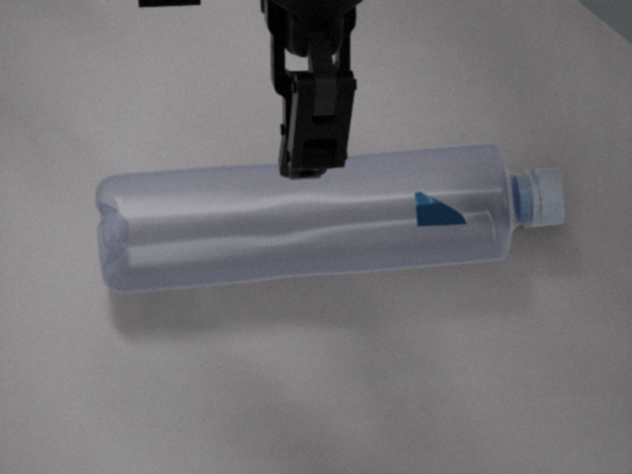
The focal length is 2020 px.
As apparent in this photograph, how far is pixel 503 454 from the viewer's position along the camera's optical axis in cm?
104.2

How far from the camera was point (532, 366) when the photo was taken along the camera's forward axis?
106.5 centimetres

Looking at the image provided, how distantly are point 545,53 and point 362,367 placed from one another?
225 millimetres

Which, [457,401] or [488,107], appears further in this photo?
[488,107]

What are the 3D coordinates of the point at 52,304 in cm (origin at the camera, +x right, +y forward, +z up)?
(-14.1, 108.2, -3.6)

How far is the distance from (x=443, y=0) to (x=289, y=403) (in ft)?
0.887

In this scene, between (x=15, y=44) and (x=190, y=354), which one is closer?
(x=190, y=354)

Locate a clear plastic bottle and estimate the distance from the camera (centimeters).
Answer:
(219,231), 103.8 centimeters

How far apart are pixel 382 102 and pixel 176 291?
0.165 meters

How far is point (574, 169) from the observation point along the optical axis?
112.3 cm

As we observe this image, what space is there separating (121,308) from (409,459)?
17.5 centimetres

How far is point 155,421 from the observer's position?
1.050 meters

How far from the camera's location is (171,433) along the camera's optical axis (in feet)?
3.433

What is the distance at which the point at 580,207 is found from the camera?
3.646 feet

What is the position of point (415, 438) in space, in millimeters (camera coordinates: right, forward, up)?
(51, 1046, -105)

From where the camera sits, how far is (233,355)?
1.068m

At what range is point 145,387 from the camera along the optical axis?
1.059m
